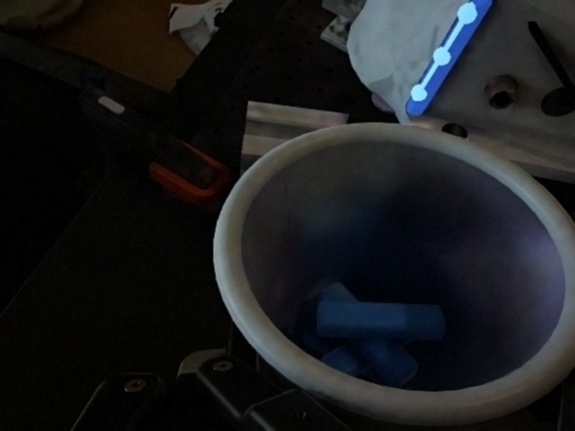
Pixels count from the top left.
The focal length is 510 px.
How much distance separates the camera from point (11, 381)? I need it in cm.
25.3 cm.
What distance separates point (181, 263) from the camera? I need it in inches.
12.0 in.
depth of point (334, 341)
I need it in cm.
18.1 cm.
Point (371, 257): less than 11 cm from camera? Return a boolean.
False
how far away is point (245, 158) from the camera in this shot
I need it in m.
0.288 m.
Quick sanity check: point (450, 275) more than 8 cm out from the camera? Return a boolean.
True
